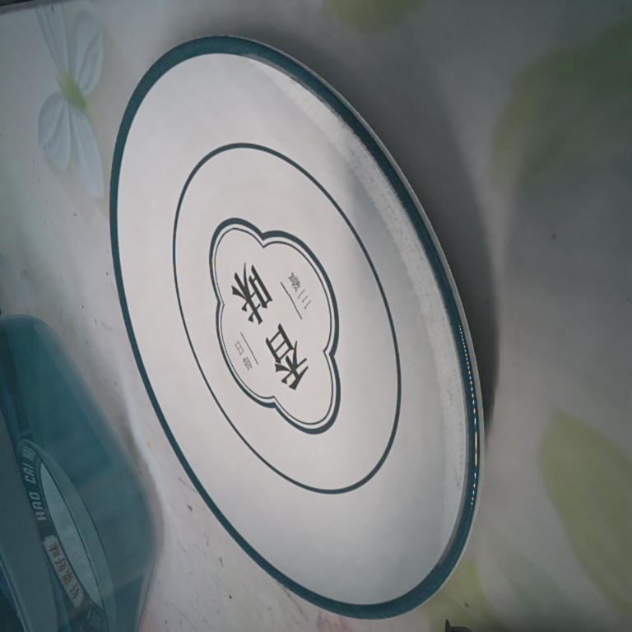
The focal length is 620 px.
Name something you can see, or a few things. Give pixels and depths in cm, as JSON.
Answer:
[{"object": "white plate", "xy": [269, 236], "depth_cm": 19.0}]

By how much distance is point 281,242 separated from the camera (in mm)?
186

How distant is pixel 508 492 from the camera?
15.3 centimetres

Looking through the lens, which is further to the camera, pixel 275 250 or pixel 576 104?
pixel 275 250

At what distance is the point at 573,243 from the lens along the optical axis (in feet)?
0.40

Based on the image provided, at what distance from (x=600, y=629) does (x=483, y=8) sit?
14.0 cm

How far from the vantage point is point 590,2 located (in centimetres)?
10.8

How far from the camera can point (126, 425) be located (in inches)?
14.53

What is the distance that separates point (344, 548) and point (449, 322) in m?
0.10

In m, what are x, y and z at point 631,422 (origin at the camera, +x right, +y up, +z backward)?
(0.063, -0.021, -0.123)

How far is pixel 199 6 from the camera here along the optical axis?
0.20 m

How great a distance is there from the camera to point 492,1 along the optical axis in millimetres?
121

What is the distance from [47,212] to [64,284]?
45mm

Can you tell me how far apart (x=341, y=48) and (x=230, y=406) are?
0.14 metres

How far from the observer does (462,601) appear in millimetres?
178

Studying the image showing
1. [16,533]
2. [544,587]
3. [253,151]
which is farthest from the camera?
[16,533]

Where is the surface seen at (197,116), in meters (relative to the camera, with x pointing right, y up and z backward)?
(-0.037, 0.062, -0.192)

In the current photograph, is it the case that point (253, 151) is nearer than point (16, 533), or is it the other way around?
point (253, 151)
